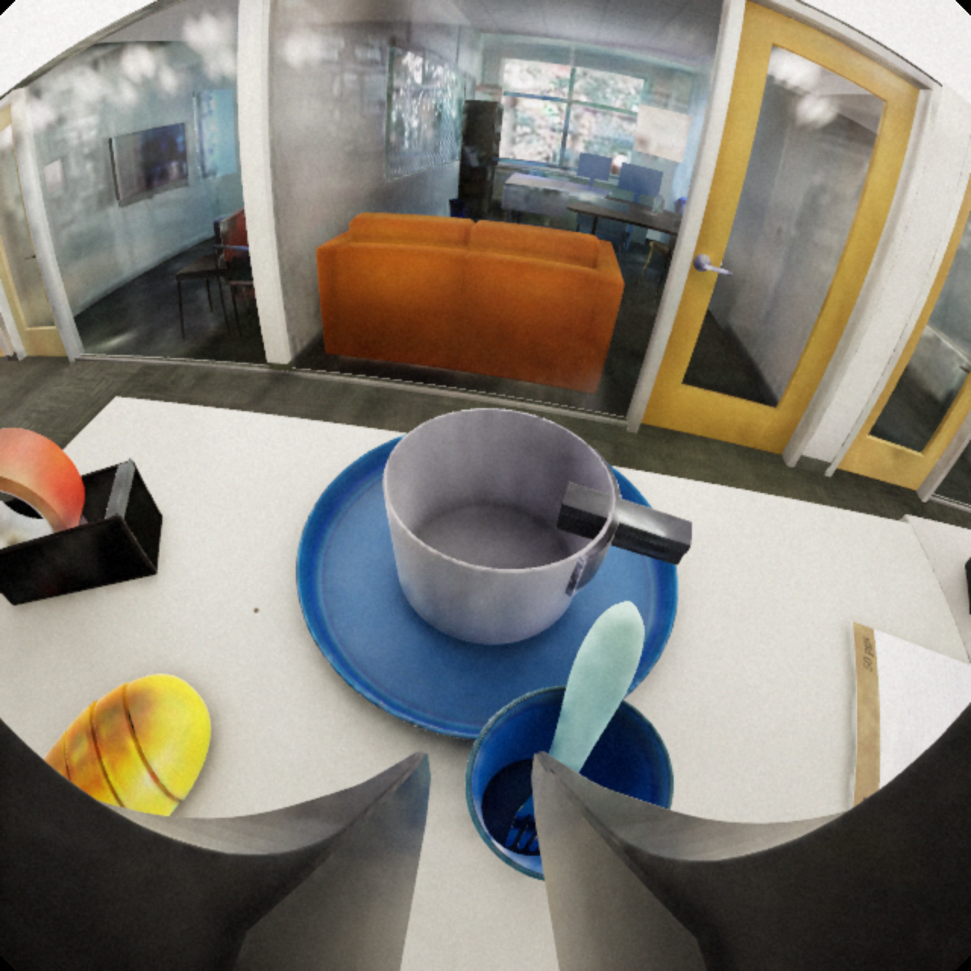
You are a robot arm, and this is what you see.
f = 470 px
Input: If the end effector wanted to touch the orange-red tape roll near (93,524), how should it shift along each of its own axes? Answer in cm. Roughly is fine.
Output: Left: 24 cm; up: 0 cm; forward: 12 cm.
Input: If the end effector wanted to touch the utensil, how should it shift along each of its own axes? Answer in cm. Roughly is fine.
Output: Right: 4 cm; up: 0 cm; forward: 4 cm.
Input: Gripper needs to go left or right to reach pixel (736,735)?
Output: Right.
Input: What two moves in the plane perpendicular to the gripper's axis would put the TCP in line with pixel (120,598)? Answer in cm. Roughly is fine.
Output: Left: 25 cm; down: 6 cm.
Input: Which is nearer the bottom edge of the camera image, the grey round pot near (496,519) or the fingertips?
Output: The fingertips.
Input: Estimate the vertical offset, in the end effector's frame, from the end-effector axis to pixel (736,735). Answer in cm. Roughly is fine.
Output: Down: 11 cm.
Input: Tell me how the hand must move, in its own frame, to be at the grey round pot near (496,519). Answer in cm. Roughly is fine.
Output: Right: 1 cm; down: 3 cm; forward: 22 cm.
